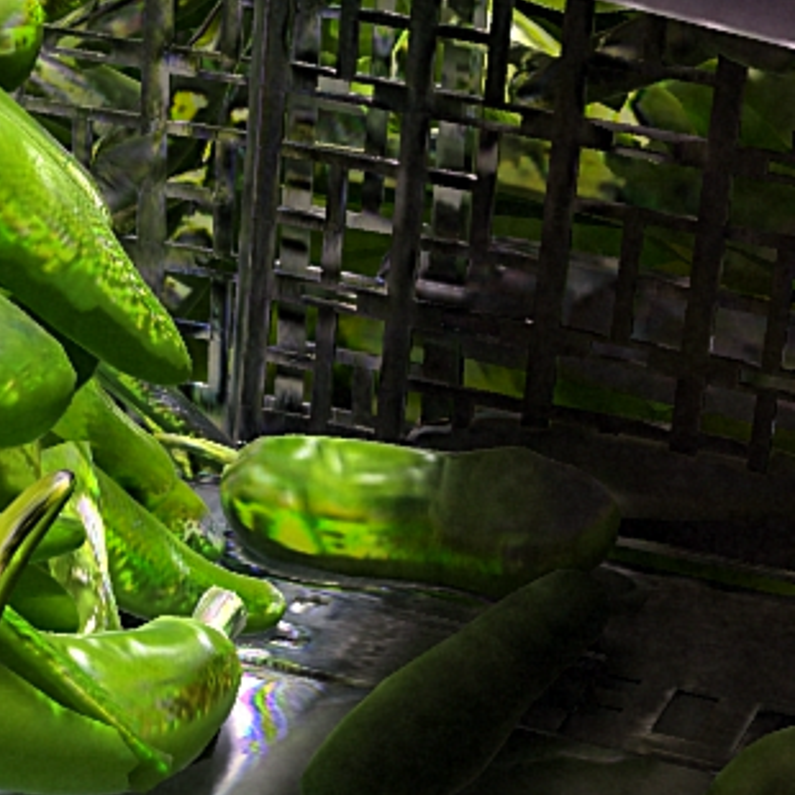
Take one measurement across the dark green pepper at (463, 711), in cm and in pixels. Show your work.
Physical size ≈ 3.1 cm
Opposite edges: (422, 654), (494, 753)
Apparent size = √((494 - 422)² + (753 - 654)²) = 122 px
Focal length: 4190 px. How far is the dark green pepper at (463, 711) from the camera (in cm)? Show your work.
Distance from the camera = focal length · physical size / apparent size = 4190 · 3.1 / 122 = 106.5 cm
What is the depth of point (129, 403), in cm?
121.5
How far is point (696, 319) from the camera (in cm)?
114.9
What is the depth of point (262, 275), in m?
1.202
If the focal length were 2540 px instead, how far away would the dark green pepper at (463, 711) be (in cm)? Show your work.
Distance from the camera = focal length · physical size / apparent size = 2540 · 3.1 / 122 = 64.5 cm
